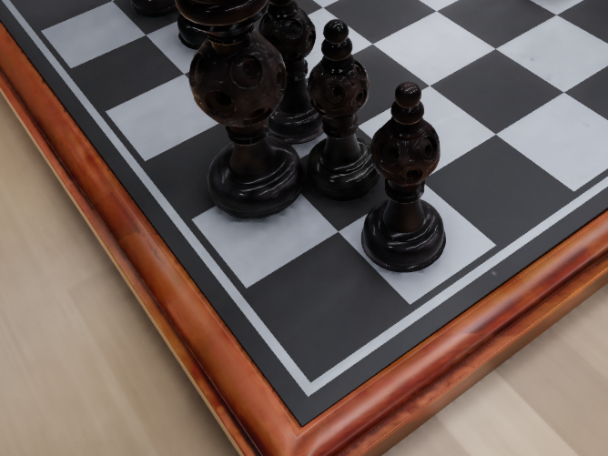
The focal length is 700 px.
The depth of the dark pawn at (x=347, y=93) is 22.6cm.
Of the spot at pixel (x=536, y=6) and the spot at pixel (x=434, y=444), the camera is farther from the spot at pixel (x=536, y=6).
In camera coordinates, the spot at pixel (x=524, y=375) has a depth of 23.0cm.
